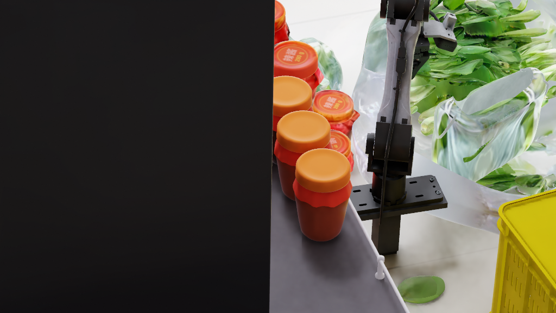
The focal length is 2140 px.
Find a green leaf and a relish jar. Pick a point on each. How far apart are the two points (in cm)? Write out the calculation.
Green leaf: pixel (415, 287), depth ≈ 399.8 cm
Relish jar: pixel (328, 180), depth ≈ 331.4 cm
Offset in the image plane ≈ 27.4 cm
Depth offset = 399.8 - 331.4 = 68.4 cm
Distance = √(offset in the image plane² + depth offset²) = √(27.4² + 68.4²) = 73.7 cm
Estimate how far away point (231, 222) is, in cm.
301.1
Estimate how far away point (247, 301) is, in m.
3.118
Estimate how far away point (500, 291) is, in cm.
381.9
